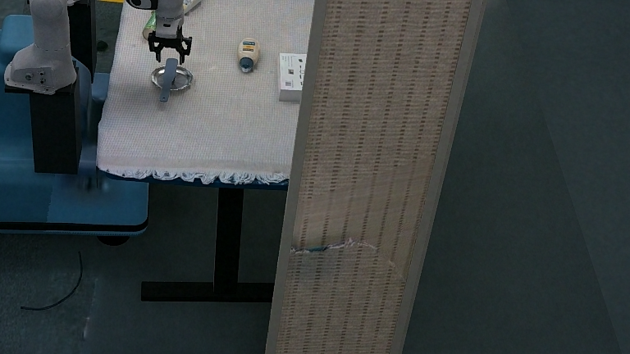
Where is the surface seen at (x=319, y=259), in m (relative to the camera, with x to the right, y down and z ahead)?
(0.014, 0.247, 3.872)

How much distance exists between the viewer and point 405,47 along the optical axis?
3.39 m

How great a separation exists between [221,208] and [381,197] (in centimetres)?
64.9

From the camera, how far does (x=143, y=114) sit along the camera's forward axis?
157.93 inches

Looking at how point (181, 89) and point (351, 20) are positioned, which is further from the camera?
point (181, 89)

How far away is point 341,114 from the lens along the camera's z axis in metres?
3.51

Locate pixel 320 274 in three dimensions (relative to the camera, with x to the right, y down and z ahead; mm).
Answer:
(16, 295, 3915)

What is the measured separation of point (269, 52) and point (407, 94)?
938 millimetres

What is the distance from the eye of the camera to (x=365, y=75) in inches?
135.16

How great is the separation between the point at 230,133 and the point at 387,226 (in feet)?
1.90

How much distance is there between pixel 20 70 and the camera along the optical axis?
13.190 ft

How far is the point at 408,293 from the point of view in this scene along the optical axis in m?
4.01

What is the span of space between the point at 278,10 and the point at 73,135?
865mm

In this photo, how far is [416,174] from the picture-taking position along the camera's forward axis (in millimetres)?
3694

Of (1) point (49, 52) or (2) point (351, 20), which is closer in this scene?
(2) point (351, 20)

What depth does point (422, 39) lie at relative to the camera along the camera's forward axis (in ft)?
11.08

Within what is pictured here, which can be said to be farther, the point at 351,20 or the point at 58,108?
the point at 58,108
